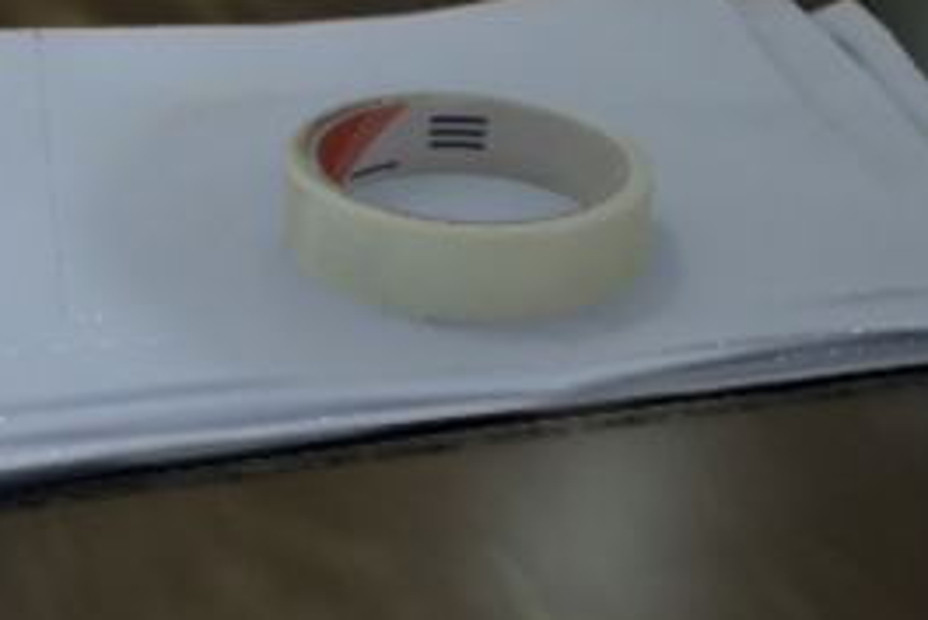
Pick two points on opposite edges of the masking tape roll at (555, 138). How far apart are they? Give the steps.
Physical span: about 9.0 cm
Edges: (283, 204), (651, 204)
Apparent span = 651 - 283 = 368 px
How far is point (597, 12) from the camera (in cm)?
57.7
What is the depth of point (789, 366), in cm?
39.9
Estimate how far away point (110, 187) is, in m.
0.471
